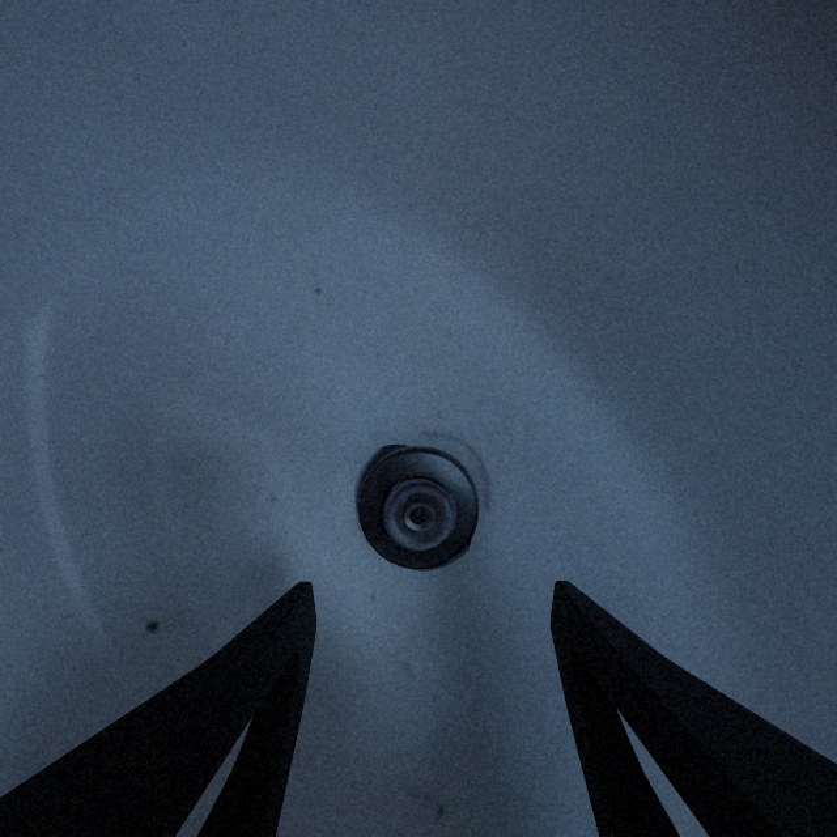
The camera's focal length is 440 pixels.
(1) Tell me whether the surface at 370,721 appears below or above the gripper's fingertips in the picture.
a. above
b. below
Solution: b
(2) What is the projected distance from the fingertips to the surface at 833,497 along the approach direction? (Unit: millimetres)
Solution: 8 mm
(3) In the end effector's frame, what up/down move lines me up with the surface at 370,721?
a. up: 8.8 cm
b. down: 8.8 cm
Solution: b
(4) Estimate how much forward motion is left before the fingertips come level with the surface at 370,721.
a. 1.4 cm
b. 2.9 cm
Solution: b
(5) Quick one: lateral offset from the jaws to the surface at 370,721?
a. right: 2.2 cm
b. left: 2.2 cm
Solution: b
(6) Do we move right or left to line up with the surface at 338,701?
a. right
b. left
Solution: b
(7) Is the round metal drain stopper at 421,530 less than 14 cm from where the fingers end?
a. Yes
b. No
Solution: a
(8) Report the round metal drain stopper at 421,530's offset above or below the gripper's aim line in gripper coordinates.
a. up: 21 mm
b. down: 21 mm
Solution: b
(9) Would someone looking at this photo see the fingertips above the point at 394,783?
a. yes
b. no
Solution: a
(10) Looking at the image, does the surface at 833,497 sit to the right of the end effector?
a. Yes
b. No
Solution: a
